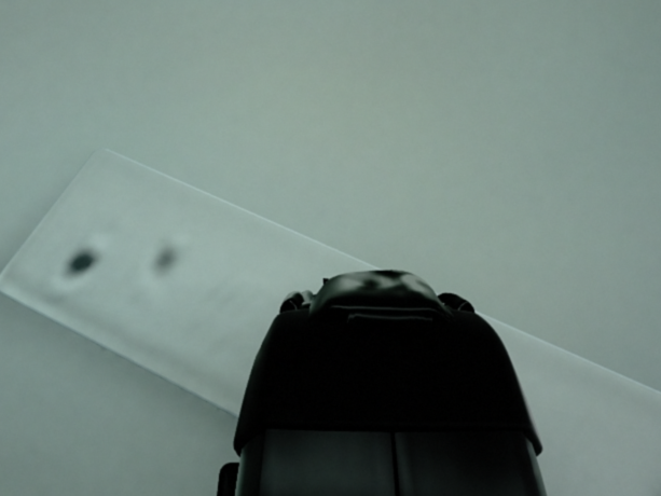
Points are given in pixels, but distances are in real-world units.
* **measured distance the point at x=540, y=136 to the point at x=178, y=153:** 6 inches
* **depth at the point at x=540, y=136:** 8 inches
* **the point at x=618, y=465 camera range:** 6 inches
